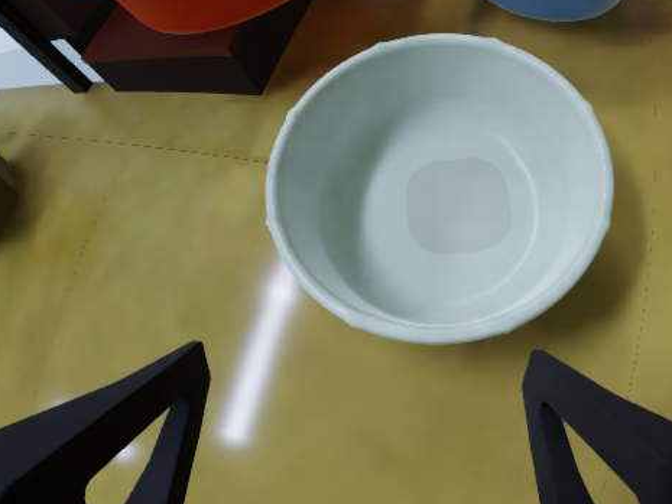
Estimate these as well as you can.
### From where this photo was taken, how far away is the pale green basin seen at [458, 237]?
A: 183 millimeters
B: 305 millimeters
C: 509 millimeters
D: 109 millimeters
C: 509 millimeters

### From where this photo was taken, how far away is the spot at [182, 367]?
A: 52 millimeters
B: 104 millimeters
B: 104 millimeters

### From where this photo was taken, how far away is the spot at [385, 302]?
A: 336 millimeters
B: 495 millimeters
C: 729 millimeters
B: 495 millimeters

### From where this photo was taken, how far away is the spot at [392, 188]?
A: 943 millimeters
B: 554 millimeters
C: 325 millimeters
B: 554 millimeters

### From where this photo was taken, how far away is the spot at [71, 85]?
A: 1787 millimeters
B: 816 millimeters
B: 816 millimeters

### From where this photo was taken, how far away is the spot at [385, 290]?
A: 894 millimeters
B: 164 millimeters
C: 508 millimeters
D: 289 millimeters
C: 508 millimeters

